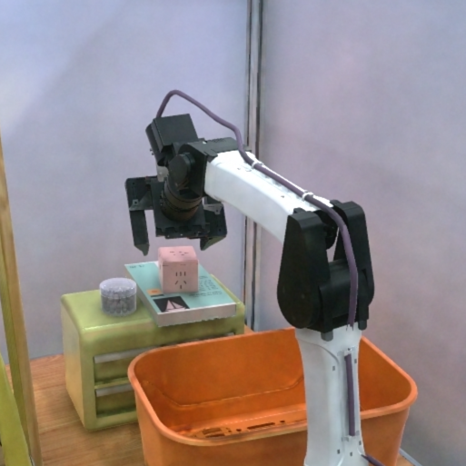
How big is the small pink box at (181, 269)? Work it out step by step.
True span ≈ 6.7 cm
Edges: (159, 269), (198, 269)
Span in pixels = 198 - 159 = 39 px
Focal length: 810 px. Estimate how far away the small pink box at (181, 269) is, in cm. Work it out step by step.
Depth = focal length * true span / span in pixels = 810 * 6.7 / 39 = 139.2 cm
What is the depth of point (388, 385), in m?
1.22
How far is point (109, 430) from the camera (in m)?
1.35
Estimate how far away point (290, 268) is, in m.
0.88
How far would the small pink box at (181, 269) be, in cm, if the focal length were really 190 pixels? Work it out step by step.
Depth = focal length * true span / span in pixels = 190 * 6.7 / 39 = 32.6 cm
